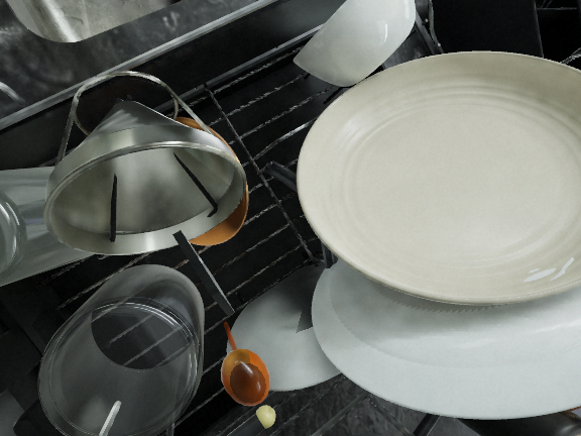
<question>distance camera the silver metal container at pixel (146, 180)
Reply in plain English.</question>
<answer>Roughly 26.1 centimetres.</answer>
<question>Estimate the distance between the camera and the white container at pixel (345, 50). Reply in plain English.</question>
<answer>About 29.0 centimetres from the camera.</answer>
<question>What's the range from the camera to the beige plate at pixel (544, 164)? Reply in plain English.</question>
<answer>It's about 25.7 centimetres away.</answer>
<question>What's the depth to the clear container at pixel (125, 388)? Reply in plain English.</question>
<answer>The depth is 20.9 centimetres.</answer>
<question>Distance of the white container at pixel (345, 50) relative to the clear container at pixel (125, 388)? Reply in plain English.</question>
<answer>It's about 26.8 centimetres.</answer>
